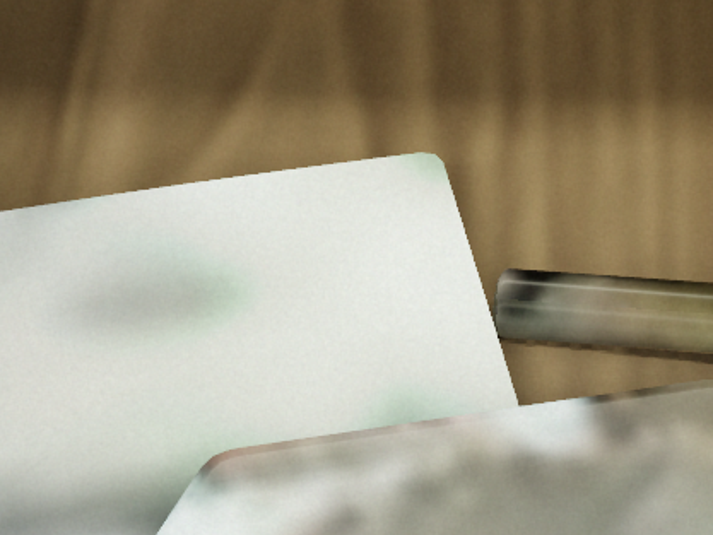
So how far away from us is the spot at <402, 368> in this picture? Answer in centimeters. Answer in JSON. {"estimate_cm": 25.1}
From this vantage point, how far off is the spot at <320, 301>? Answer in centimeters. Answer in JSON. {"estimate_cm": 25.6}
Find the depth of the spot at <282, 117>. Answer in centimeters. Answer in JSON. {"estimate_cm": 28.7}
